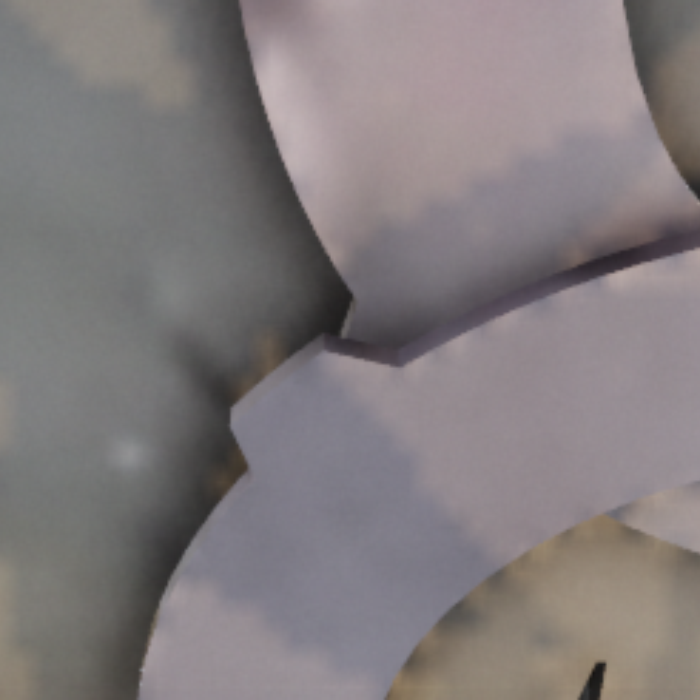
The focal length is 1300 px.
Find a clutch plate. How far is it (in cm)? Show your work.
Pixel: (507, 120)
Endpoints: (270, 127), (628, 28)
Size in the image = √((628 − 270)² + (127 − 28)²) = 371 px
Actual size ≈ 2.0 cm
Depth = focal length × actual size ÷ size in the image = 1300 × 2.0 ÷ 371 = 7.0 cm
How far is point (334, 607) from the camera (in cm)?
9.1
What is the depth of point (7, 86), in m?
0.075
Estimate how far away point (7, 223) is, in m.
0.080
